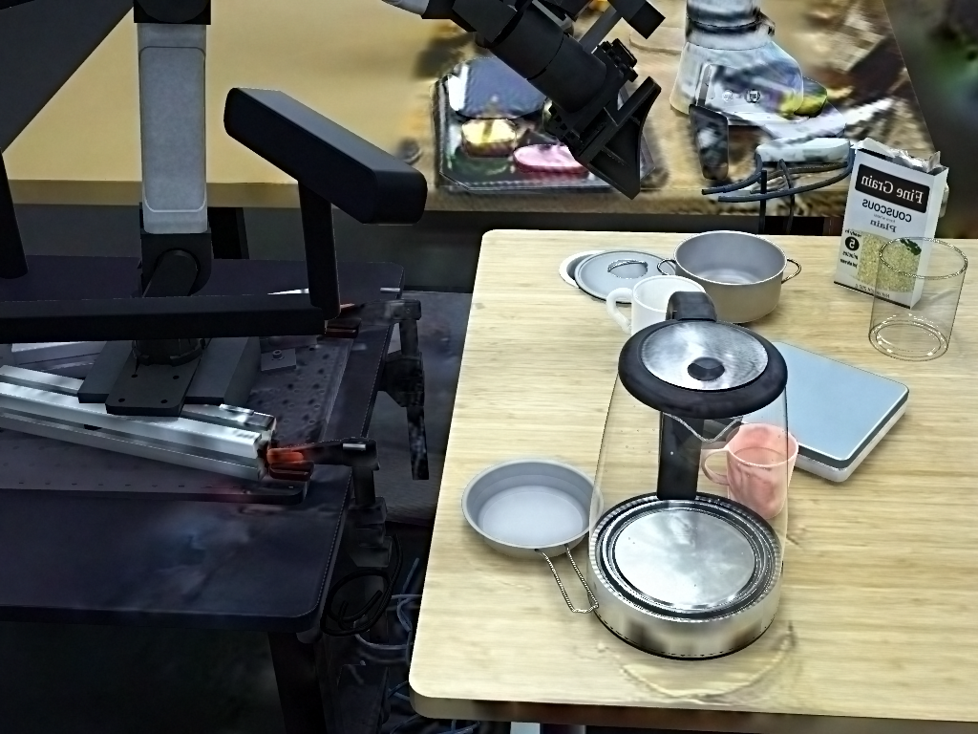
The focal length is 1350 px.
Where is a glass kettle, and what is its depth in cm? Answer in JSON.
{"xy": [723, 469], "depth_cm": 95.5}
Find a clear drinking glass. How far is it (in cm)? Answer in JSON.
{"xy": [912, 299], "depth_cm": 134.2}
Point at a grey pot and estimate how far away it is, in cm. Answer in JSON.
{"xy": [732, 274], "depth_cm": 153.0}
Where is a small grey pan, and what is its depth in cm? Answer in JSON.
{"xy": [526, 493], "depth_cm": 121.3}
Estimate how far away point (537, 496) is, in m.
1.210
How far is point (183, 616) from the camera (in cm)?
111.4
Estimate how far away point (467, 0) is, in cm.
116.2
